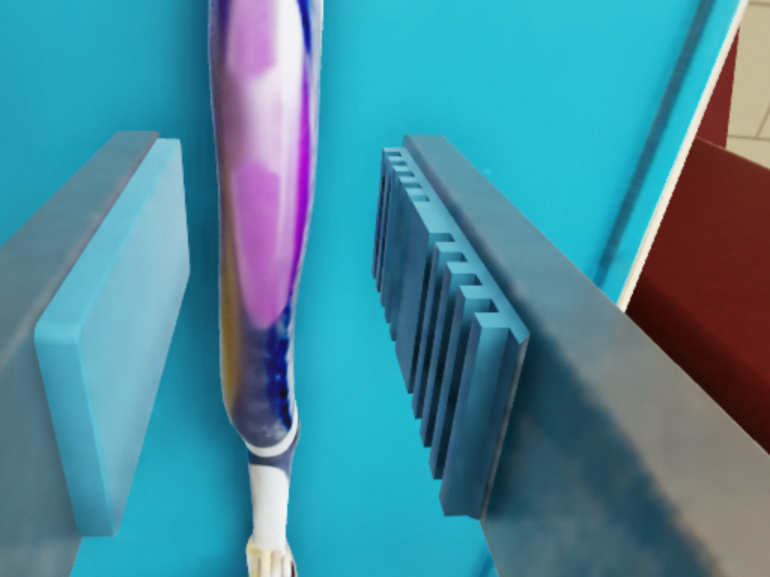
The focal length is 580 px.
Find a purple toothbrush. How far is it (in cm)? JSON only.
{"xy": [263, 93], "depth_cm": 8.7}
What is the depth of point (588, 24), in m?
0.098
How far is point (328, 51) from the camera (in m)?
0.098
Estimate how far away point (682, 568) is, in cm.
2.6
